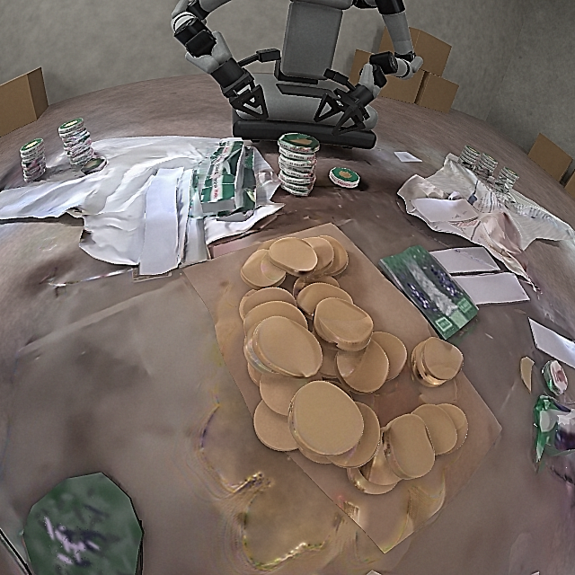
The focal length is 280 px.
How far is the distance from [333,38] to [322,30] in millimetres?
48

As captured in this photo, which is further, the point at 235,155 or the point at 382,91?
the point at 382,91

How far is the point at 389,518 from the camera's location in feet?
0.93

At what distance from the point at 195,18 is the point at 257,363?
2.134ft

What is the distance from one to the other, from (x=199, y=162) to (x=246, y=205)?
0.30 metres

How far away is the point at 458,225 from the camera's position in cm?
73.8

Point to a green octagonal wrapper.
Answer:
(91, 533)

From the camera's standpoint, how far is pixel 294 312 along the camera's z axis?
0.40m

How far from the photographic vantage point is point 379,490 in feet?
0.97

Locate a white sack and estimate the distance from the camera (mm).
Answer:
(507, 216), 787 mm

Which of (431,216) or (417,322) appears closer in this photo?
(417,322)

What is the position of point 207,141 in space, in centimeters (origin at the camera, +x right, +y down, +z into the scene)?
(-27.6, -50.1, 85.0)

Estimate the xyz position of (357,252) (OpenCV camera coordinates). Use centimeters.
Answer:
(15.1, -7.5, 59.6)

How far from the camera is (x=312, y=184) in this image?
2.282 ft

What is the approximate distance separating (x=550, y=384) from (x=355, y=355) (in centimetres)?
52.6

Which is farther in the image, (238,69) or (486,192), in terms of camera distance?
(486,192)

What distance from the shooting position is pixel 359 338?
383 mm

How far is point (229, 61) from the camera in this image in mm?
405

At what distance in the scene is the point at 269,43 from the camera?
67.42 inches
